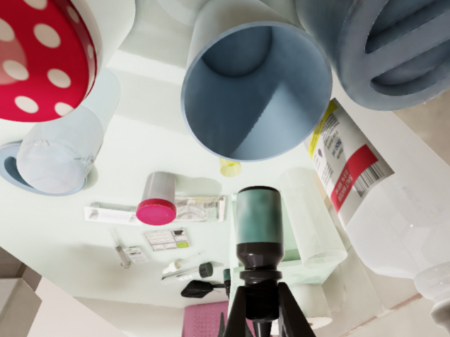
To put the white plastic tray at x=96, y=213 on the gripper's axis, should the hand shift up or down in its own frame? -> down
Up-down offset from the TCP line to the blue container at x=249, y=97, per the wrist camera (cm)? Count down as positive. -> -5.2
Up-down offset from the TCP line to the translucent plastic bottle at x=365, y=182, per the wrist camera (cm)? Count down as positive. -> -1.9
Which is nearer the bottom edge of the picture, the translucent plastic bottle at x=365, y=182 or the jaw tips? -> The jaw tips.
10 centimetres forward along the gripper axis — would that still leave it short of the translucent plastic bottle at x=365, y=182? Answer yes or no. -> No.
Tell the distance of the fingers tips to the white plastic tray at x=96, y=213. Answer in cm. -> 35.4
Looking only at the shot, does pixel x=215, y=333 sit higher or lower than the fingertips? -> Lower.
